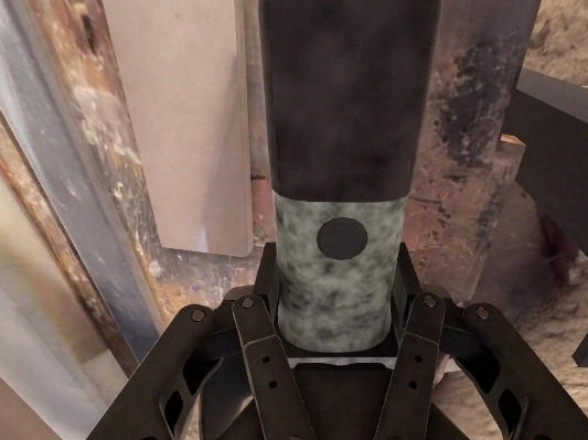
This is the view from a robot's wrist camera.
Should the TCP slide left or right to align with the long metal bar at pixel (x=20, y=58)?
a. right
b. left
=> b.
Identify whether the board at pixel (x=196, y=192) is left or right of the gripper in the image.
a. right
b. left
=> b.
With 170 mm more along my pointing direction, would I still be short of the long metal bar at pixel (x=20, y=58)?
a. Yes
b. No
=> b.
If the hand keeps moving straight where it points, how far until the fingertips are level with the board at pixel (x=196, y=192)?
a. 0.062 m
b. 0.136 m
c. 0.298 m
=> a.
